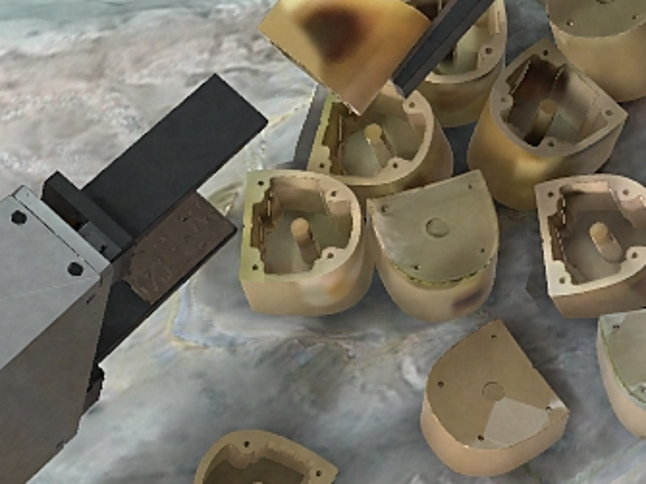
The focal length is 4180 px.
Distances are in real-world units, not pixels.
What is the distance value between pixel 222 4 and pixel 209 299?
12.0cm

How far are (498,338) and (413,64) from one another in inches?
5.55

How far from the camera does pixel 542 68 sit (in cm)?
165.1

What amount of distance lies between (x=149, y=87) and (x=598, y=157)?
0.181 m

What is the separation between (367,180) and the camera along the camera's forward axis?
162.5 centimetres

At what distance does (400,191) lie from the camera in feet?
5.350

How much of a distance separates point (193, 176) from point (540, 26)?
0.269 metres

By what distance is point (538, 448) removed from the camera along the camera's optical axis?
63.62 inches

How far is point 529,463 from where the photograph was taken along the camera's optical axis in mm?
1627

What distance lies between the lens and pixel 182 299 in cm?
163.2

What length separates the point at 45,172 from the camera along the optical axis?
1.661 m

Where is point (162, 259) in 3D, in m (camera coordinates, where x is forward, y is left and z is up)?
(1.536, 0.059, -0.006)

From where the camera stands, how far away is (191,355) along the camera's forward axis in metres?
1.628

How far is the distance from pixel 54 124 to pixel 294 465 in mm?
173

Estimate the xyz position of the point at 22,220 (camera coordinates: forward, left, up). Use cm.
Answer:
(140.8, 10.1, 0.7)

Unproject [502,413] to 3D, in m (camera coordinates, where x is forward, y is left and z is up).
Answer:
(1.594, -0.068, -0.065)

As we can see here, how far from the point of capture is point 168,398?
162.9 centimetres
